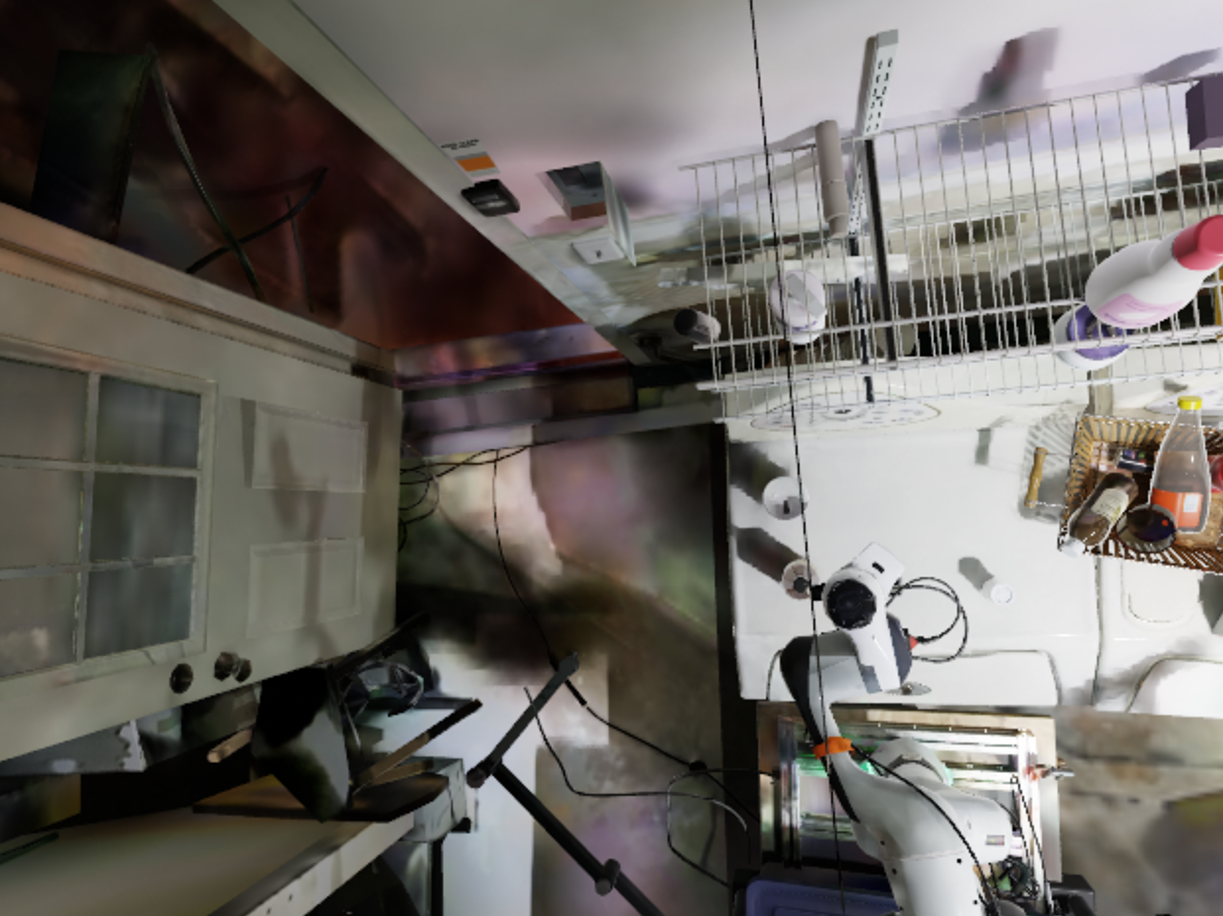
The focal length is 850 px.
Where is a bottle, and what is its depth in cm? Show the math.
Location: (1190, 467)
Edge pixels: (1179, 408), (1179, 531)
Size in pixels = 531 - 408 = 123 px
Actual size: about 22.5 cm
Depth = focal length * actual size / size in pixels = 850 * 22.5 / 123 = 155.5 cm
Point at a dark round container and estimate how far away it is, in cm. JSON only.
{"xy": [1147, 534], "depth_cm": 154.2}
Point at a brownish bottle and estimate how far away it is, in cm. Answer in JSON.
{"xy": [1095, 528], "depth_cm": 149.4}
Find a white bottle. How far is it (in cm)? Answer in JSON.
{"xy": [1133, 280], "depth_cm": 90.7}
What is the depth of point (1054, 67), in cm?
99.0
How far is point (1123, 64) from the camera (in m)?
0.994
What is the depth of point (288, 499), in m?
2.210
